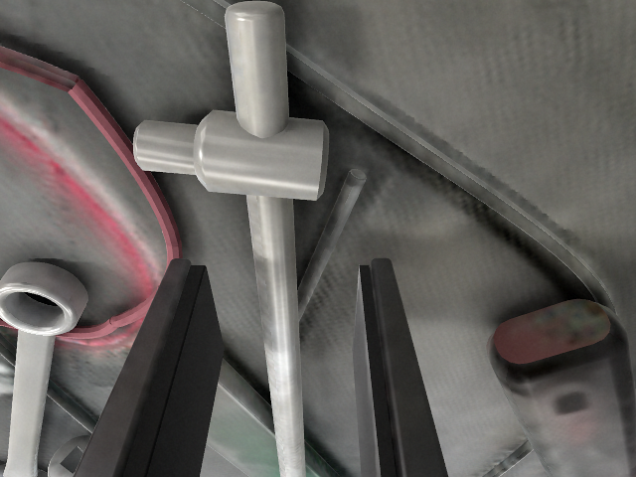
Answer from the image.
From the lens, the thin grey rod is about 114 millimetres away.
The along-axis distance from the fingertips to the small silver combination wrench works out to 9 millimetres.
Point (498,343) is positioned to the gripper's right.
